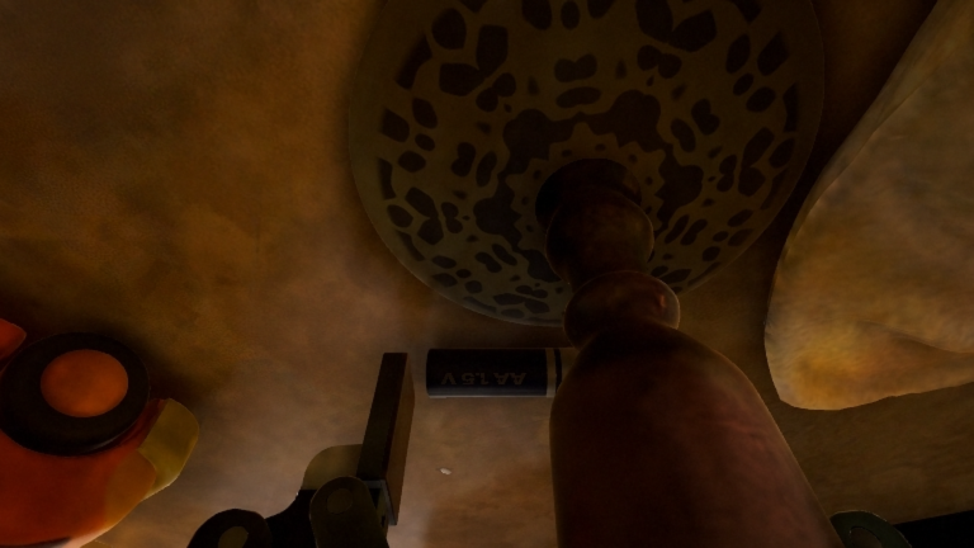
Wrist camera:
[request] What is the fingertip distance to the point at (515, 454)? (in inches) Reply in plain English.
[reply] Close to 2.4 in.
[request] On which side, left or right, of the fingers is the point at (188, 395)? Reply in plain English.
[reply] The answer is left.
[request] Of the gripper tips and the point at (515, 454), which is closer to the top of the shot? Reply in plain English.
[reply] The gripper tips are nearer the top of the shot than the point at (515, 454).
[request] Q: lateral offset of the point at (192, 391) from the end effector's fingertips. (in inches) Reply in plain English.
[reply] My estimate is 4.3 in left.
